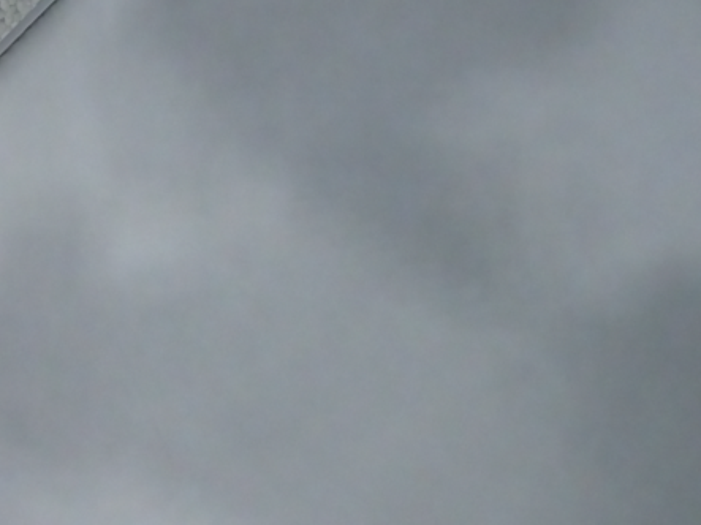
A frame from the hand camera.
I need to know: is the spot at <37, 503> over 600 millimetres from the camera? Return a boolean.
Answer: False
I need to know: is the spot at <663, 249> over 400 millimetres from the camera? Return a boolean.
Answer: False
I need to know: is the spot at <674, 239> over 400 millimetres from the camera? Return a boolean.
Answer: False
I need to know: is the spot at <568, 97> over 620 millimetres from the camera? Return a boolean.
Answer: False
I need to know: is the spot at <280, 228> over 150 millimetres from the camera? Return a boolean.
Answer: True
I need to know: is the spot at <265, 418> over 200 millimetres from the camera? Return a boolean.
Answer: True
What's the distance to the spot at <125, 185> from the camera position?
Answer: 326 millimetres
